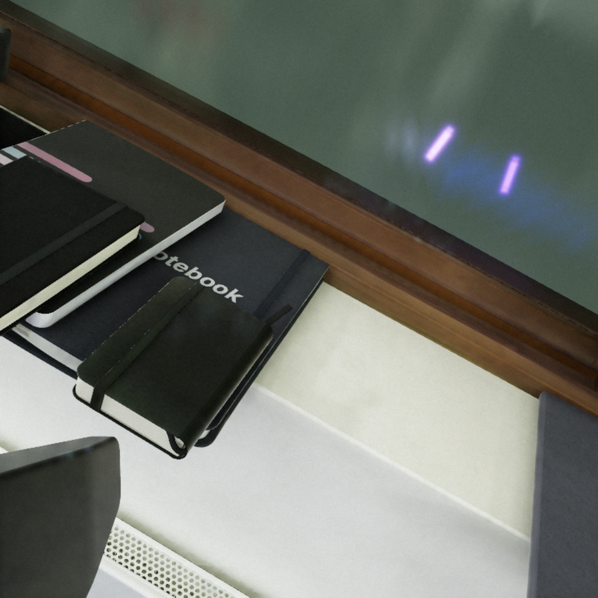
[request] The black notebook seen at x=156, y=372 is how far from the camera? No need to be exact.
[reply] 35 cm
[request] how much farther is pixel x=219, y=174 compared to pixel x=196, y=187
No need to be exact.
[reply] 8 cm
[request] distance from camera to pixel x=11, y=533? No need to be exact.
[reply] 7 cm
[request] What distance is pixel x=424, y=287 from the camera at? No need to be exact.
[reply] 57 cm
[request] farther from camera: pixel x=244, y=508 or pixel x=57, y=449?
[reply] pixel x=244, y=508
